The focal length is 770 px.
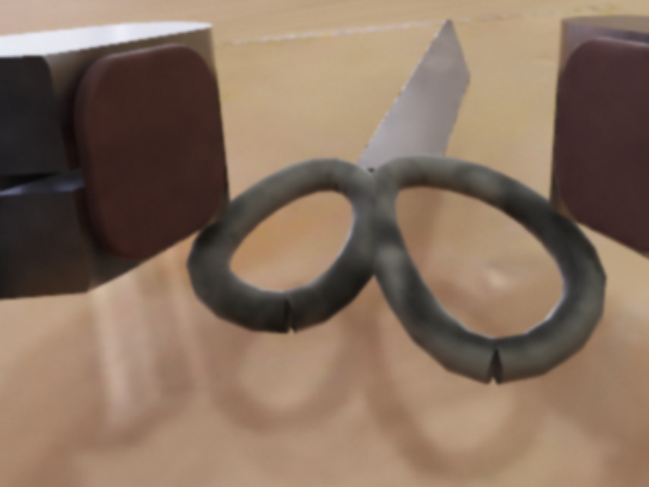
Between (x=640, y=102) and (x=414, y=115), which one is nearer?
(x=640, y=102)

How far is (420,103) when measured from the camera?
17.9 cm

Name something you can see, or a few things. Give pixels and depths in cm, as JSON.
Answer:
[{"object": "scissors", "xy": [420, 111], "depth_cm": 17.6}]

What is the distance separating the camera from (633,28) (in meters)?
0.114

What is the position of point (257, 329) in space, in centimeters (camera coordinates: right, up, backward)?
(-1.1, -1.4, -12.4)

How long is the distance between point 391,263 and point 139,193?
0.136 ft

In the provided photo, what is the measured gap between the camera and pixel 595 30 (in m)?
0.119

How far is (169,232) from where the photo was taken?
12.4 centimetres

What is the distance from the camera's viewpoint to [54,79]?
103 millimetres

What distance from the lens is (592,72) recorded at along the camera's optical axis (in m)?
0.117

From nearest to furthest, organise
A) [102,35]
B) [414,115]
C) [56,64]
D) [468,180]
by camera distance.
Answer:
1. [56,64]
2. [102,35]
3. [468,180]
4. [414,115]

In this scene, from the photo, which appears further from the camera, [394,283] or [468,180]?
[468,180]

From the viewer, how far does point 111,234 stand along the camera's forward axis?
0.368 feet

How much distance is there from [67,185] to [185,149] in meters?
0.021

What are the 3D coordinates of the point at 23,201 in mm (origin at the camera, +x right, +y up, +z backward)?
(-40, 5, -108)

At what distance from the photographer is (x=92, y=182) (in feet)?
0.357

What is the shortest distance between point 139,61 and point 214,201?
0.029 meters

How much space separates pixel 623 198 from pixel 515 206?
0.099 feet
